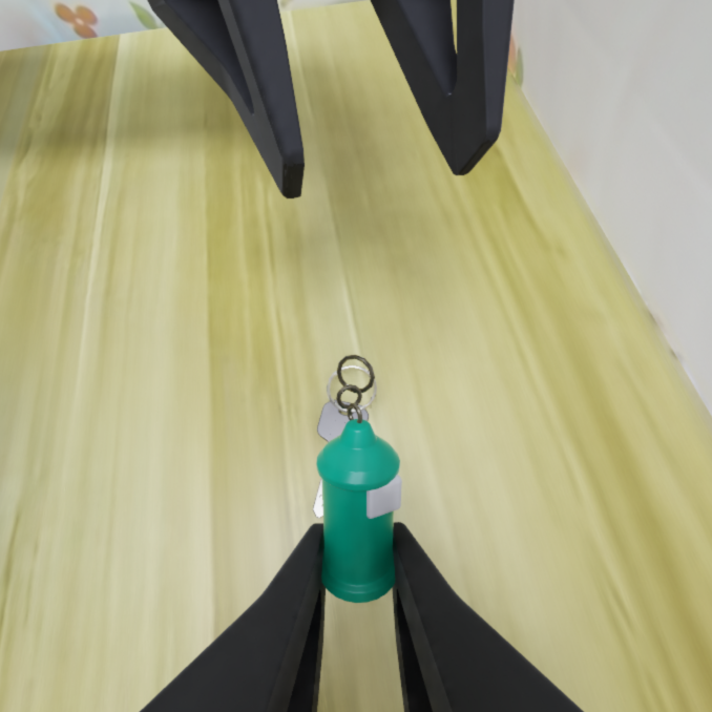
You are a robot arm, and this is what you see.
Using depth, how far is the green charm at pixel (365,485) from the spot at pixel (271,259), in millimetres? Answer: Roughly 225 millimetres.
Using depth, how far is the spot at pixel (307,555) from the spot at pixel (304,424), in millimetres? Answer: Roughly 143 millimetres.
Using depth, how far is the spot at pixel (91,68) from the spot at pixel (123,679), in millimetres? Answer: Roughly 478 millimetres.
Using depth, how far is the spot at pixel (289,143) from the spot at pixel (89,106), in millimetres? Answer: Roughly 405 millimetres.
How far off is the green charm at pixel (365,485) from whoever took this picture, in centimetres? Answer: Roughly 8.0 centimetres.
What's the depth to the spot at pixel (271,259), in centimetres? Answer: Roughly 27.7 centimetres.
